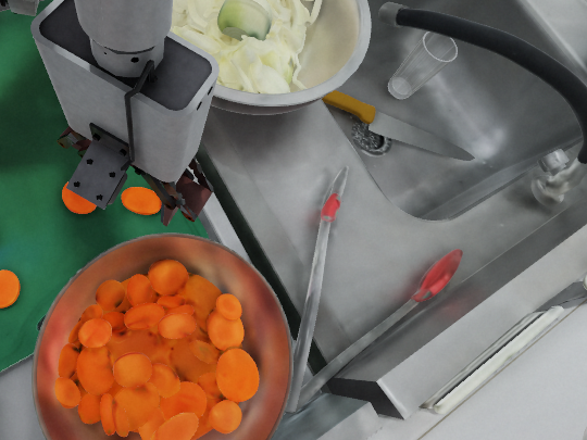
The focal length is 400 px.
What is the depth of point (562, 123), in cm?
76.4
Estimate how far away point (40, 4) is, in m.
0.551
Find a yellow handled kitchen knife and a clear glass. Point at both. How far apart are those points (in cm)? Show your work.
Yellow handled kitchen knife: at (394, 129), depth: about 87.2 cm
Clear glass: at (438, 48), depth: about 82.9 cm
Difference in the image plane: about 17.5 cm
Depth difference = 87.2 - 82.9 = 4.3 cm
Straight-line distance = sqrt(difference in the image plane^2 + depth difference^2) = sqrt(17.5^2 + 4.3^2) = 18.0 cm
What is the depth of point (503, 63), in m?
0.823
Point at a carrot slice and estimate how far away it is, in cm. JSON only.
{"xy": [186, 424], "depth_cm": 36.9}
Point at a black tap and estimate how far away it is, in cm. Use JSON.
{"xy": [491, 41], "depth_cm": 44.3}
